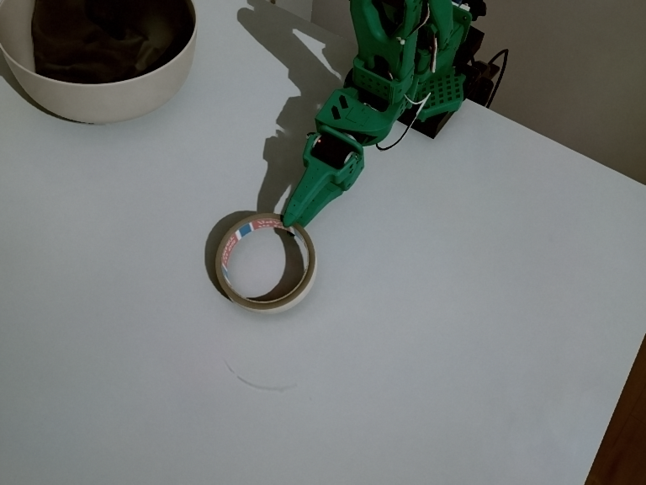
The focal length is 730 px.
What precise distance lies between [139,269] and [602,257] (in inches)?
18.04

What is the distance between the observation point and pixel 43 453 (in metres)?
0.58

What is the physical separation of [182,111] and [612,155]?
3.717 feet

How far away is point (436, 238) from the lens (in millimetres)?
736

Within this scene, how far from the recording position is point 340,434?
60.9 cm

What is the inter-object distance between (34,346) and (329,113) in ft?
1.11

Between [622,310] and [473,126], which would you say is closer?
[622,310]

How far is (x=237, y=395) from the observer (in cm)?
62.0

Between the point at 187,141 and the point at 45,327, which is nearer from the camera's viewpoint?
the point at 45,327

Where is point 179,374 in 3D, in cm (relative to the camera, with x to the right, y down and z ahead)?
(-12.2, 11.2, 62.6)

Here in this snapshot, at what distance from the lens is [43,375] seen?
2.011 feet

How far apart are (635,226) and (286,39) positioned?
45.4cm

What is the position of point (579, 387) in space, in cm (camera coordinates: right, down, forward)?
(23.0, 13.0, 65.5)

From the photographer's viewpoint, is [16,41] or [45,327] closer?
[45,327]

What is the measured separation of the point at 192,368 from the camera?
63.0cm

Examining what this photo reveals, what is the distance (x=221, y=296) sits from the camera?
67.3 cm

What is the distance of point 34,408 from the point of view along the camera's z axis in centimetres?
59.6
